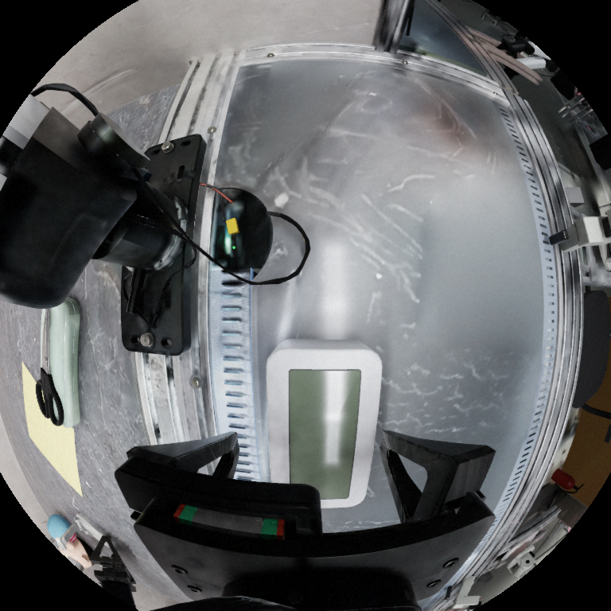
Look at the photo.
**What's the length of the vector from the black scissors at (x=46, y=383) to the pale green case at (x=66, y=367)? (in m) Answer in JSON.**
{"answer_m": 0.052}

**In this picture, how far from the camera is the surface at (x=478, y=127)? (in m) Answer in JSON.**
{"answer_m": 0.188}

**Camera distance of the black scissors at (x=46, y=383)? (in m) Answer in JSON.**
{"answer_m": 0.162}

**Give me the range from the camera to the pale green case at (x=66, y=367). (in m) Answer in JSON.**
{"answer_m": 0.176}

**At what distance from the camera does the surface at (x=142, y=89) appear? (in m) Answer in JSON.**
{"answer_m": 0.227}

